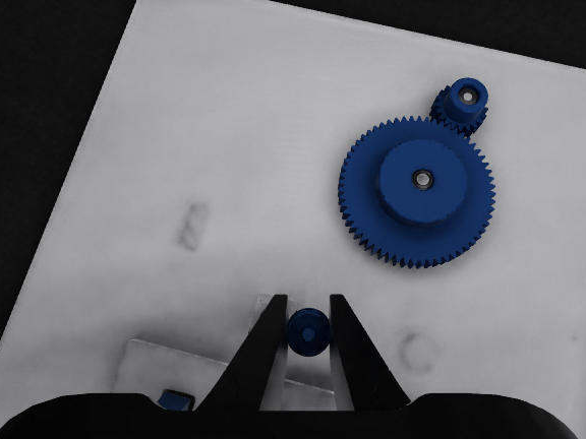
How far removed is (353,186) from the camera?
18.7 cm

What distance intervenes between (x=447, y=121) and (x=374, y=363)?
0.12 m

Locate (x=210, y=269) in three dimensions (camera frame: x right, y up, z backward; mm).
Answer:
(-33, -20, -192)

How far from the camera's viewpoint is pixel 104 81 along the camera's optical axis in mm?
214

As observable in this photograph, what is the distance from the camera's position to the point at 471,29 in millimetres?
221

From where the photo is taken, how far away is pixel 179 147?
0.20 m

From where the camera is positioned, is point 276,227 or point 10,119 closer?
point 276,227

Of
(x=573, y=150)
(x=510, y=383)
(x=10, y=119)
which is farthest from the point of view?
(x=10, y=119)

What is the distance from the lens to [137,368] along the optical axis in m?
0.17

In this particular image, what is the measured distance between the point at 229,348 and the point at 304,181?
0.07 meters

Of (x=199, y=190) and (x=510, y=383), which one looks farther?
(x=199, y=190)

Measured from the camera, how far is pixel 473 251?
18.9cm

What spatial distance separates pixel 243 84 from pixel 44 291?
119 mm

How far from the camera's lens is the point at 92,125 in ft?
0.69

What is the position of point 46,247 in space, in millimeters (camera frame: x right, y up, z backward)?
(-100, -11, -197)

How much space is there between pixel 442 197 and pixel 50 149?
169 mm

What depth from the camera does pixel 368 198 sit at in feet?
0.61
